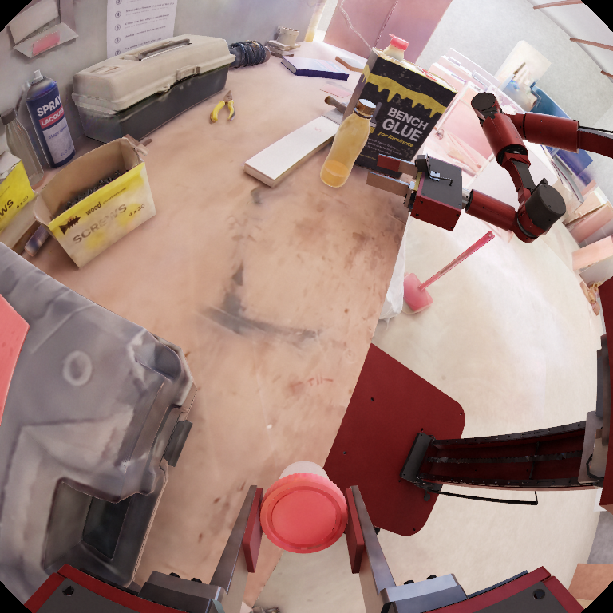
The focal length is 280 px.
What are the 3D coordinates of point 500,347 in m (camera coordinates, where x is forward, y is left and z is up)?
(1.589, -1.303, -0.277)

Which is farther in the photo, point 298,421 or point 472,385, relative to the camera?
point 472,385

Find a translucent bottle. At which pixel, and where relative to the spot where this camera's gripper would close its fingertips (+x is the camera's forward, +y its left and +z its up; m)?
(33, 171), offset (0.182, 0.505, 0.356)

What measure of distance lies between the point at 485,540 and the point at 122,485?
6.337ft

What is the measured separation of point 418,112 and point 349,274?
1.139 feet

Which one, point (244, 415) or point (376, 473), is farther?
point (376, 473)

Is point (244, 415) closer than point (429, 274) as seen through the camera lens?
Yes

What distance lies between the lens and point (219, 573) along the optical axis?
64 millimetres

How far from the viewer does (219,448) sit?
0.280 meters

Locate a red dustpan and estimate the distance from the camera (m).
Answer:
(418, 299), 1.379 m

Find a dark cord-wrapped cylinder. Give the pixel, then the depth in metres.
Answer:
[243, 54], 0.609 metres

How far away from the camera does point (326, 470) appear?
73.4 centimetres

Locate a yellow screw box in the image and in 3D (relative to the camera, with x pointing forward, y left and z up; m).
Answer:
[78, 228], at (0.264, 0.284, 0.097)

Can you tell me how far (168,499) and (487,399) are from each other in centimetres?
172.5

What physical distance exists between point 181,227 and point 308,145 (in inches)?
12.08

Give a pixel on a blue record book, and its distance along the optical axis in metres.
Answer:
(324, 71), 0.737 metres

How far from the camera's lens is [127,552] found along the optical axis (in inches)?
5.18

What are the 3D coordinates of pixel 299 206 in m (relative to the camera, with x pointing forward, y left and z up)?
(0.455, 0.011, 0.168)

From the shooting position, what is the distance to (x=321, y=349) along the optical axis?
14.26 inches

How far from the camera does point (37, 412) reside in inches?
4.09

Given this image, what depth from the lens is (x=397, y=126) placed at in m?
0.452

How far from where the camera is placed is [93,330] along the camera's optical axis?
13.7 cm
